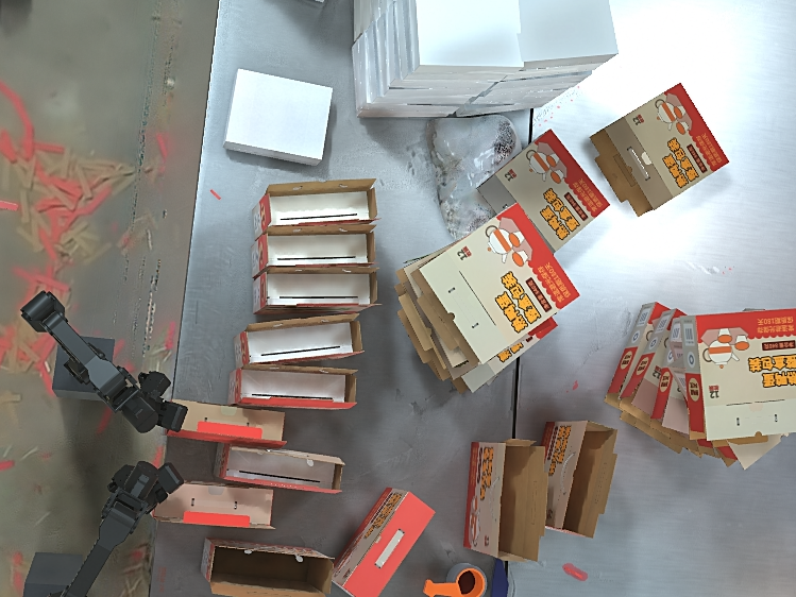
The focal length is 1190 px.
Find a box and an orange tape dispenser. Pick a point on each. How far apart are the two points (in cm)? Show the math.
Box: pixel (538, 165), depth: about 337.0 cm
Orange tape dispenser: pixel (472, 577), depth: about 318.5 cm
Difference in the image plane: about 112.3 cm
Depth difference = 337.0 - 318.5 = 18.5 cm
Total distance = sqrt(difference in the image plane^2 + depth difference^2) = sqrt(112.3^2 + 18.5^2) = 113.8 cm
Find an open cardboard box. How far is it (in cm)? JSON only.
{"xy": [315, 573], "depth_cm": 299.5}
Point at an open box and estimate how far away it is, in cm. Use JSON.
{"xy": [241, 342], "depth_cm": 299.9}
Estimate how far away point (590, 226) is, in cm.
346.7
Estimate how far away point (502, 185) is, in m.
3.330
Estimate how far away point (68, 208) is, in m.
3.877
